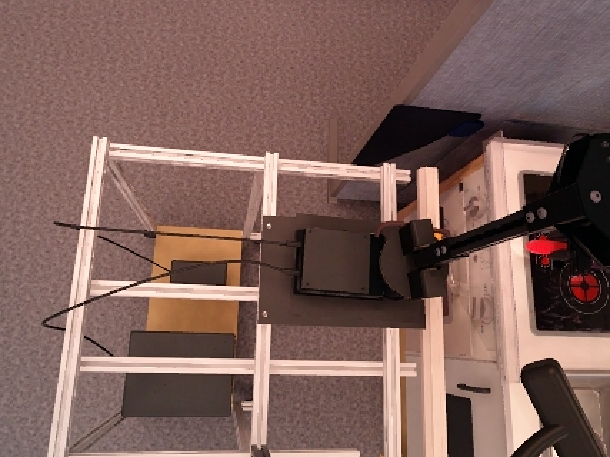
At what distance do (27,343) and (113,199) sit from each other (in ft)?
1.406

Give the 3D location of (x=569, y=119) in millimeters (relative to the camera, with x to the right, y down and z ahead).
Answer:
(507, -210, 893)

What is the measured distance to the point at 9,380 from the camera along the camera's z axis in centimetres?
116.2

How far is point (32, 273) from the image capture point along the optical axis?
4.025 ft

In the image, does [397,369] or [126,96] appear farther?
[126,96]

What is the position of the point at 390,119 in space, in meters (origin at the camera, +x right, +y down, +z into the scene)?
(0.166, -0.211, 0.899)

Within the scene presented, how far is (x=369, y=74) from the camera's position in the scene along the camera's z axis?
5.068 ft

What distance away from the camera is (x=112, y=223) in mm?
1292

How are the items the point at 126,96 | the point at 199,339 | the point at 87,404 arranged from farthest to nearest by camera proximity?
the point at 126,96 → the point at 87,404 → the point at 199,339

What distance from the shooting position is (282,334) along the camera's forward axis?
1303 mm

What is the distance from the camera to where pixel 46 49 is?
4.504 ft

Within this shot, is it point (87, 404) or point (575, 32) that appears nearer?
point (575, 32)

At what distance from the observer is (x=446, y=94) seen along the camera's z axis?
818mm

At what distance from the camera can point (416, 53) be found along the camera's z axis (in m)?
1.597

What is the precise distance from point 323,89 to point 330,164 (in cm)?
81.2

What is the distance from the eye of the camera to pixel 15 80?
4.382ft

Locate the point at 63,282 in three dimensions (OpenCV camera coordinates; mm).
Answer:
(-640, 142, 1235)

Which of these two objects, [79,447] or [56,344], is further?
[56,344]

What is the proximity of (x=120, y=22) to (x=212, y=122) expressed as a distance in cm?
42.4

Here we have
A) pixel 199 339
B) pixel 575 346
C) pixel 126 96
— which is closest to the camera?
pixel 575 346

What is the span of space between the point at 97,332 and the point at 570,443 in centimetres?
116.2

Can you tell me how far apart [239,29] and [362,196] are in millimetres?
674

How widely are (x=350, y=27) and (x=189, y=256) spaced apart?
0.949 metres
